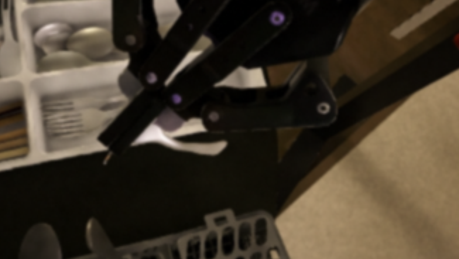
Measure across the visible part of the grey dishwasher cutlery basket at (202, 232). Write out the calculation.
True size: about 13.5 cm
Edges: (131, 244), (283, 244)
Apparent size = 283 - 131 = 152 px
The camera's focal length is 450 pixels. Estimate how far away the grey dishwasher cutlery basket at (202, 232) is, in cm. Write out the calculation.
Distance from the camera = focal length * true size / apparent size = 450 * 13.5 / 152 = 40.0 cm
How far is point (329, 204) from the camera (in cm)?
133.0
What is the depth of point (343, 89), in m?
1.48
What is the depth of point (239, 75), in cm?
60.7
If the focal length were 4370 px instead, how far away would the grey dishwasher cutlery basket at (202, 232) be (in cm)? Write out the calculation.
Distance from the camera = focal length * true size / apparent size = 4370 * 13.5 / 152 = 388.1 cm
